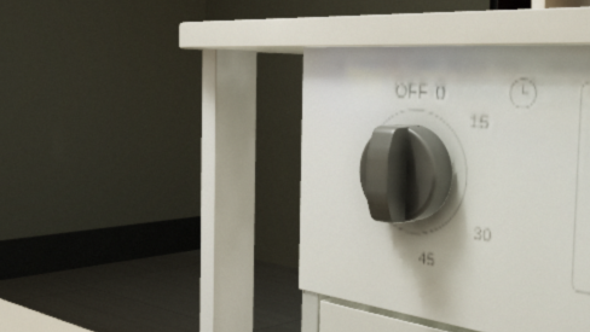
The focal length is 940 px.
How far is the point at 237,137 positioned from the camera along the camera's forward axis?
0.51m

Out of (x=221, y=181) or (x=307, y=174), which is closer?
(x=307, y=174)

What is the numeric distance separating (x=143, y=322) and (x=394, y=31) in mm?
1690

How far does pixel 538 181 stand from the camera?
0.35m

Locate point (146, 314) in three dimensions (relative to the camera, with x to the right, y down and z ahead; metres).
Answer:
(-0.325, 0.326, 2.060)

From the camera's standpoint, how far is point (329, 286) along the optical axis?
431 millimetres

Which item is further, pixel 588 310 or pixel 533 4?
pixel 533 4

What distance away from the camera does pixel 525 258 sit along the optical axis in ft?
1.18

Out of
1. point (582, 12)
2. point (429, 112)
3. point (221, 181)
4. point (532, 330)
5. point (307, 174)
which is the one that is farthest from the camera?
point (221, 181)

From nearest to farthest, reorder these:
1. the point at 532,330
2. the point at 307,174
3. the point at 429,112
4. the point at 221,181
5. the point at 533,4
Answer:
the point at 532,330
the point at 429,112
the point at 307,174
the point at 221,181
the point at 533,4

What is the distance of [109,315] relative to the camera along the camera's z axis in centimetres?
204.5

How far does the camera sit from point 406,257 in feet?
1.31

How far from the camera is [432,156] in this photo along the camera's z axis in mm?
372

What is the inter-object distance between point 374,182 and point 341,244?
2.25 inches

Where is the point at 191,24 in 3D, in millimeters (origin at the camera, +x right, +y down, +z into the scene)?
(-52, -71, 476)

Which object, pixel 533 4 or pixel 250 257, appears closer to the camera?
pixel 250 257

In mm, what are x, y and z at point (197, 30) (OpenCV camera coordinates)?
(-49, -68, 472)

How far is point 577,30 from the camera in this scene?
329 millimetres

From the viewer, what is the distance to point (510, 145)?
14.20 inches

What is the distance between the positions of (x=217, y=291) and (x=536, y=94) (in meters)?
0.23

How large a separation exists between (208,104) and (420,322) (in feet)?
0.56

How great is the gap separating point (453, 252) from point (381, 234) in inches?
1.50
